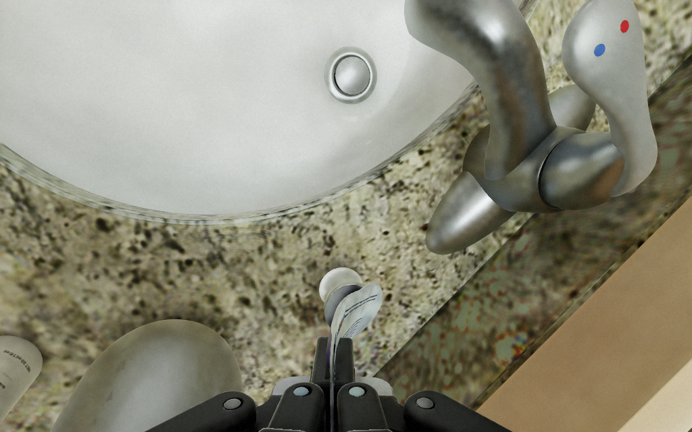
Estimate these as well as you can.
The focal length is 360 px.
Which of these two is further from the camera: the point at x=365, y=62, the silver faucet @ x=509, y=148?
A. the point at x=365, y=62 B. the silver faucet @ x=509, y=148

A.

How far does the camera sit from the tap handle @ x=595, y=43?
A. 6 cm B. 12 cm

B.

Find the distance between the point at x=347, y=370 and the camera.
A. 21 cm B. 4 cm C. 7 cm D. 12 cm

D.

Which one is closer up, the point at x=164, y=329 or the sink drain stopper @ x=348, y=72?
A. the point at x=164, y=329 B. the sink drain stopper @ x=348, y=72

A.

How far from the camera would you say the point at x=586, y=135 is?
A. 9 cm B. 2 cm C. 18 cm D. 5 cm

C.

What is the distance between the camera and the point at x=626, y=98?
A. 22 cm B. 13 cm

B.

